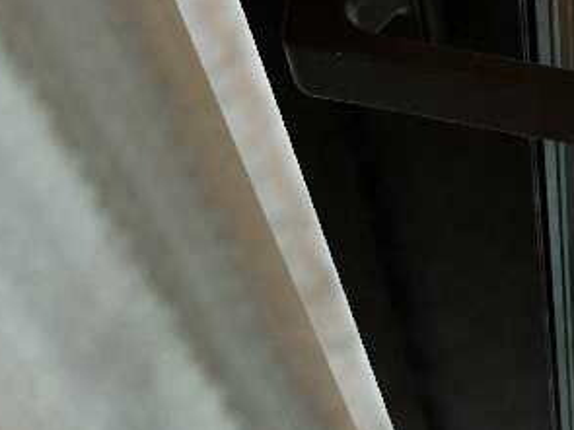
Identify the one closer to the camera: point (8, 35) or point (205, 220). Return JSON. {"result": "point (8, 35)"}
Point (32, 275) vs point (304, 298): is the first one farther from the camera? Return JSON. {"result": false}
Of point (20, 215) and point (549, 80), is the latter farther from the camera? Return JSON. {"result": true}
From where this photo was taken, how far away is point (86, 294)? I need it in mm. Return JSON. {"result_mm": 176}
